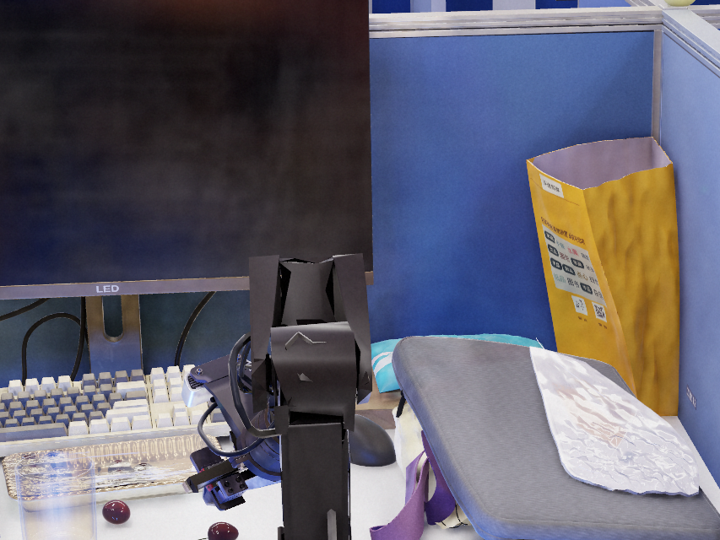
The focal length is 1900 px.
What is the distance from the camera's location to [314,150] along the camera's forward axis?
214.7 centimetres

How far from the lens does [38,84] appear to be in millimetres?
2100

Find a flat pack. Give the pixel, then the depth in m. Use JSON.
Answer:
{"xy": [615, 446], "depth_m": 1.963}

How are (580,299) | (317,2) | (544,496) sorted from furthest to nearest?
(580,299)
(317,2)
(544,496)

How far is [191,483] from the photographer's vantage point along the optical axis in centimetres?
168.0

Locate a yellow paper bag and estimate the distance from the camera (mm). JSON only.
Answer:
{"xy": [630, 258], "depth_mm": 2178}

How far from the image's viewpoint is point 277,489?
80.58 inches

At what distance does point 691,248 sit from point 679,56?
0.733 ft

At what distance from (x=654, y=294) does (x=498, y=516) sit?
49.0 centimetres

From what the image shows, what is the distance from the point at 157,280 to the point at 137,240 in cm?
5.3

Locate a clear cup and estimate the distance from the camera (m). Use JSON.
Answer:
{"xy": [57, 515], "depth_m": 1.859}

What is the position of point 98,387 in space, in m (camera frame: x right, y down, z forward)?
(-0.308, 0.139, 2.234)

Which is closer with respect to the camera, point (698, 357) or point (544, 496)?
point (544, 496)

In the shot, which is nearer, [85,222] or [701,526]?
[701,526]

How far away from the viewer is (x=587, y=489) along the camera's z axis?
74.13 inches

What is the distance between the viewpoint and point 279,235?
2.17 meters

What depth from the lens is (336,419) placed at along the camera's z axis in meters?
1.36

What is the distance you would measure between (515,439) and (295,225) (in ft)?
1.27

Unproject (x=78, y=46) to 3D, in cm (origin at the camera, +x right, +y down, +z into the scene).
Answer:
(-31.1, -24.6, 209.2)

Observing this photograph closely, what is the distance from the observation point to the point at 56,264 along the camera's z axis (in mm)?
2159
